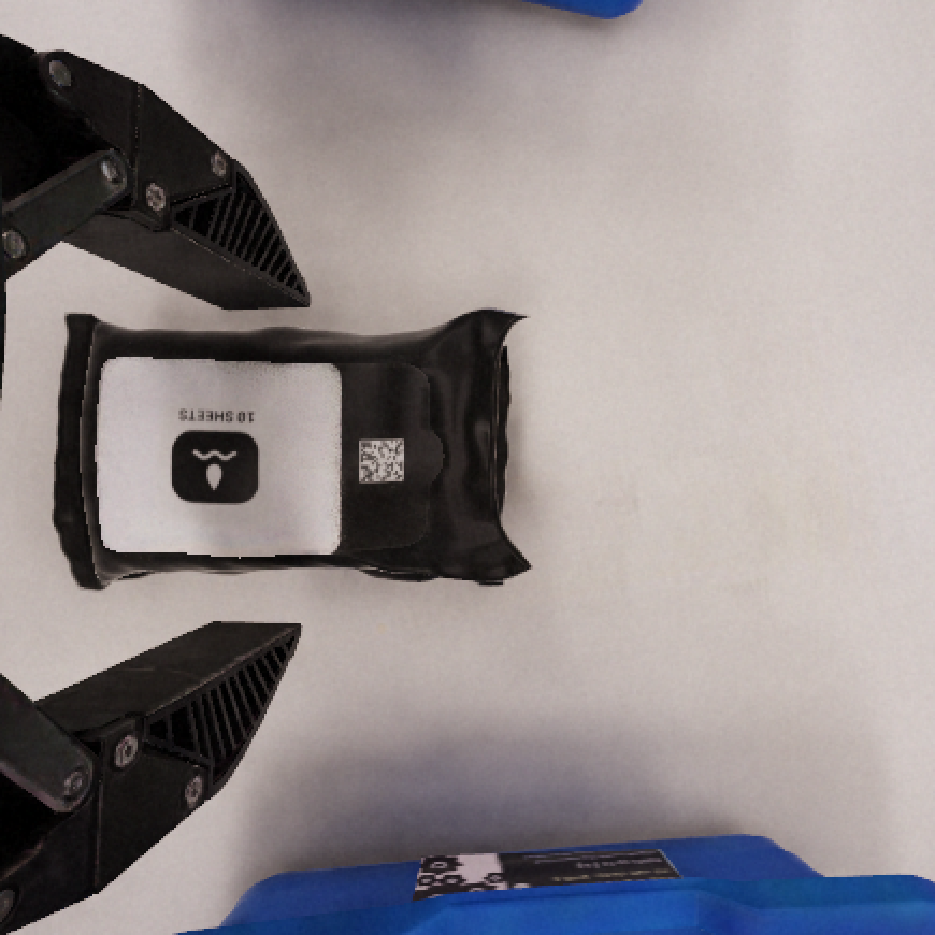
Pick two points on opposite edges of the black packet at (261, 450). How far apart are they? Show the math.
Actual size ≈ 12.9 cm
Edges: (56, 452), (496, 448)
Size in pixels = sqrt((496 - 56)^2 + (452 - 448)^2) = 440 px
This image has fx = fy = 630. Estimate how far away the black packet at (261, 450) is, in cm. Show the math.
Depth = focal length * actual size / size in pixels = 630 * 12.9 / 440 = 18.5 cm
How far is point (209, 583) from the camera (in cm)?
21.9
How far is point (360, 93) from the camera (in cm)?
24.5
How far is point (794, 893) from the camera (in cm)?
16.6
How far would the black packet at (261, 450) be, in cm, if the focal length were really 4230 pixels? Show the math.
Depth = focal length * actual size / size in pixels = 4230 * 12.9 / 440 = 124.0 cm
